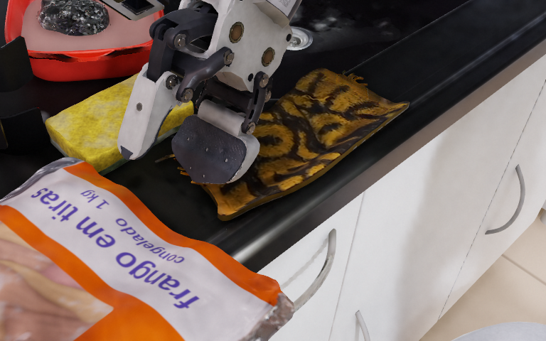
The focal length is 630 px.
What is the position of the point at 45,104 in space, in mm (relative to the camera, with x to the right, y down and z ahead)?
(-197, -57, 544)

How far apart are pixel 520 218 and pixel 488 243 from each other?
0.152 m

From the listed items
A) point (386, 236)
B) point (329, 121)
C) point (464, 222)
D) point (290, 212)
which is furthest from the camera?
point (464, 222)

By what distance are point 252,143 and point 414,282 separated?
54.4 cm

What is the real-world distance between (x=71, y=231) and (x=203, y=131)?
0.356 ft

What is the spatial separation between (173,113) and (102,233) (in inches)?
6.02

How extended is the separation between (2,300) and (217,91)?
0.606 ft

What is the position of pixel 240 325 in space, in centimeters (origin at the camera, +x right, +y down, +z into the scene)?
(-1.8, 8.6, 34.8)

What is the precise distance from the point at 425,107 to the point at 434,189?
18.2 cm

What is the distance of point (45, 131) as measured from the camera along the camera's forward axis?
51.9 centimetres

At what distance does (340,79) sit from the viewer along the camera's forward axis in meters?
0.587

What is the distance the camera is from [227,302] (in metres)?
0.359

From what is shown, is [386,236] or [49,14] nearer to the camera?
[49,14]

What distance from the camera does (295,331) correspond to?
62.9 cm

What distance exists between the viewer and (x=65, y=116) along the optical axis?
19.81 inches

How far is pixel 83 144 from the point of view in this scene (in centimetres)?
48.0

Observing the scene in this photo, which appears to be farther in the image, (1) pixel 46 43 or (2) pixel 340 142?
(1) pixel 46 43

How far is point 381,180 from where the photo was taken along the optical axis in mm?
573

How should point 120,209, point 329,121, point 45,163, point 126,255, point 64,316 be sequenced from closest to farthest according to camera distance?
1. point 64,316
2. point 126,255
3. point 120,209
4. point 45,163
5. point 329,121

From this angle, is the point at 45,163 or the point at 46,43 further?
the point at 46,43

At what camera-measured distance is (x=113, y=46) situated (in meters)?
0.569

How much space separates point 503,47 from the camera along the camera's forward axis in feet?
2.080

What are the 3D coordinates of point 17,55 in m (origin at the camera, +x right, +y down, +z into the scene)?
(-0.198, -0.089, 0.487)
